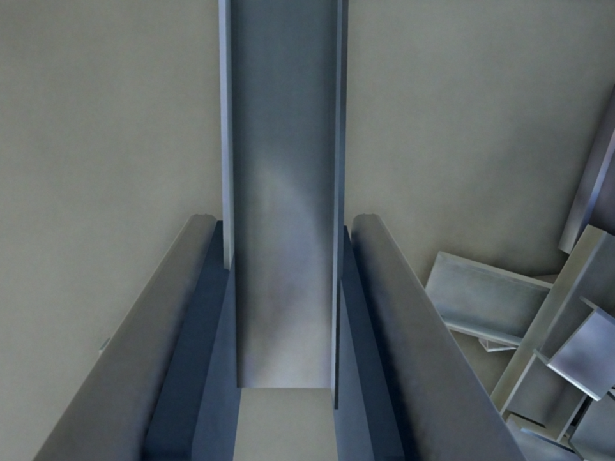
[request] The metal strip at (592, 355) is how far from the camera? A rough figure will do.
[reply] 10 centimetres
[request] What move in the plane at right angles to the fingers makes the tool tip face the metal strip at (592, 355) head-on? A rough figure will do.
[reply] Right 5 centimetres / down 2 centimetres
